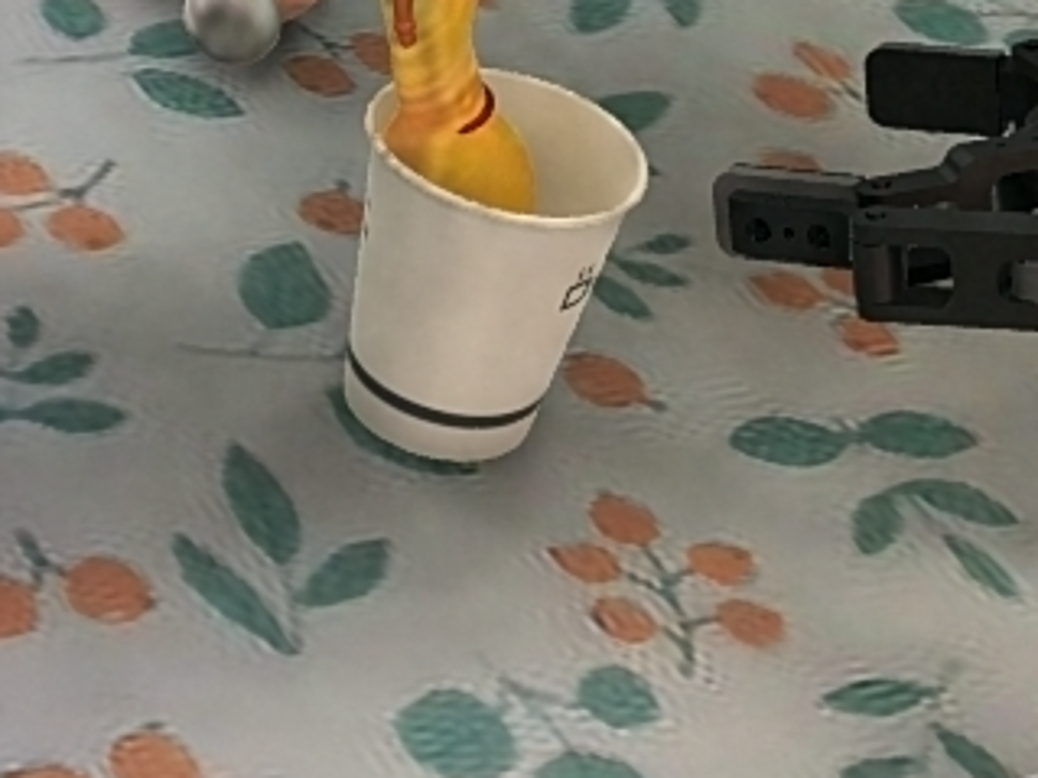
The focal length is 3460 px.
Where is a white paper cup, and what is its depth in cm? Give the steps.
Location: (505, 297)
Opposite edges: (358, 255), (598, 275)
Size in the image = sqrt((598 - 358)**2 + (275 - 255)**2) = 241 px
Real size ~ 6.3 cm
Distance = focal length * real size / size in the image = 3460 * 6.3 / 241 = 90.4 cm
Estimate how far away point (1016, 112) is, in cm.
89.8
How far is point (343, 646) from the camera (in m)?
0.85
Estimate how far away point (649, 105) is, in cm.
112.4
